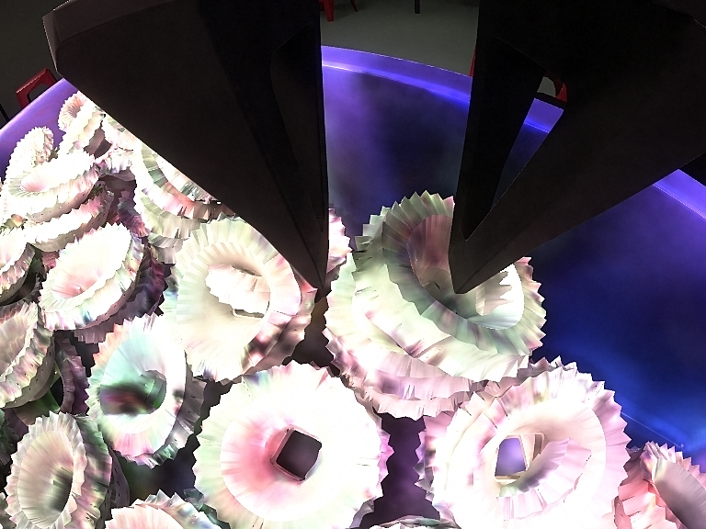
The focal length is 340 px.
Prompt: Please report the distance between the lens and the white ruffled ring at pixel (416, 283).
Response: 0.084 m

Prompt: Distance of the spot at pixel (405, 61) from the lens?
Response: 0.110 m

Prompt: Estimate the camera's range to the spot at pixel (56, 198).
Response: 0.132 m

